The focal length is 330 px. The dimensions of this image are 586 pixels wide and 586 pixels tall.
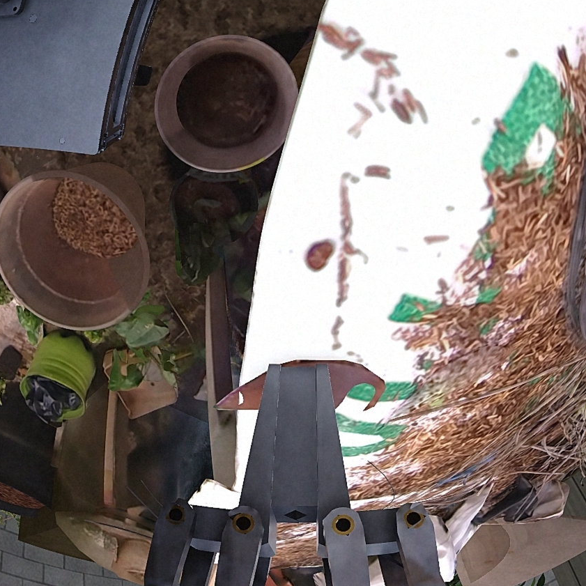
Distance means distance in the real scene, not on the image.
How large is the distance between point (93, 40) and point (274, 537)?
20.30 inches

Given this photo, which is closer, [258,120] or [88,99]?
[88,99]

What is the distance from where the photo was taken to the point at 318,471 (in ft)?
0.29

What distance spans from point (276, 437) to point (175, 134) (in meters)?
0.66

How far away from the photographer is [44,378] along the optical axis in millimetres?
823

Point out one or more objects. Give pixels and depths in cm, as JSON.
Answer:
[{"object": "green bucket", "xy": [52, 389], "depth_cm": 84.6}, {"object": "brown dry leaf", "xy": [346, 369], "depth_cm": 12.8}, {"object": "dark plant", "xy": [201, 204], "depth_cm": 69.3}]

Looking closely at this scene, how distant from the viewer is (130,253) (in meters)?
0.82

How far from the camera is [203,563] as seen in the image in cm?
8.2

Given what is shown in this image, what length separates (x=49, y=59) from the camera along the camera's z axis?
0.914 feet

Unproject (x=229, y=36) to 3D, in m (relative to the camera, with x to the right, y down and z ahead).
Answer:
(-0.116, -0.446, 0.450)

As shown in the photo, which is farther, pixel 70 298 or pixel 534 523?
pixel 70 298

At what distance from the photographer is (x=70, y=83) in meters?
0.31

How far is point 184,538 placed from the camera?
68mm

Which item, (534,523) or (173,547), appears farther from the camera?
(534,523)

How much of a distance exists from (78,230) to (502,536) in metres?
1.20

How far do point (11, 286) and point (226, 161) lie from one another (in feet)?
1.92

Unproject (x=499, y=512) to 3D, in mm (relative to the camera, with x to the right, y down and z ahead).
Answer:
(302, 326, 344)

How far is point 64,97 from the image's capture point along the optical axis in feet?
1.04
